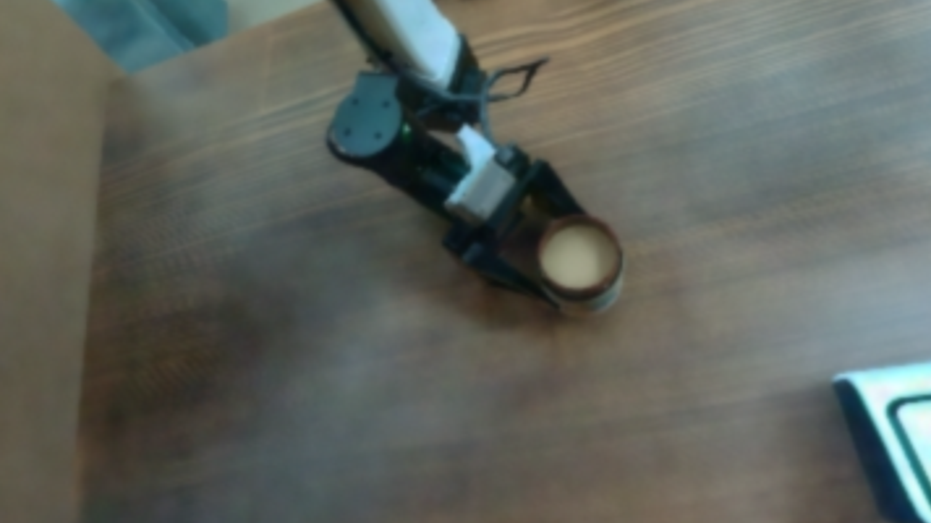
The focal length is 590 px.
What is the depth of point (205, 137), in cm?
69.1
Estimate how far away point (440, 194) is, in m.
0.501
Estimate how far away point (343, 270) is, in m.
0.591
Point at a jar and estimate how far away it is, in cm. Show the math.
Location: (563, 270)
Edges: (580, 215), (580, 315)
Size in pixels = 315 − 215 = 100 px
Real size ≈ 8.0 cm
Depth = focal length × real size / size in pixels = 590 × 8.0 / 100 = 47.2 cm
